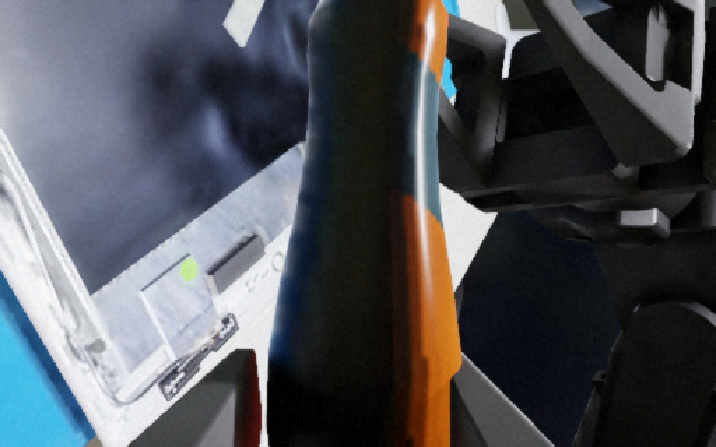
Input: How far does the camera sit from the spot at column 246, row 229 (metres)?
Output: Around 0.243 metres
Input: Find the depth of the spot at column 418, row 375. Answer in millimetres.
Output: Around 69 millimetres
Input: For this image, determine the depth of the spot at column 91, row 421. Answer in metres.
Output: Around 0.180 metres
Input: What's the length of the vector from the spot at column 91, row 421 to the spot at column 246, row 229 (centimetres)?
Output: Around 9.2 centimetres
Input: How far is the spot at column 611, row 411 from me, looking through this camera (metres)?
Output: Around 0.337 metres
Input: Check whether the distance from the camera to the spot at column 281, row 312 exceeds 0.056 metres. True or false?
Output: True
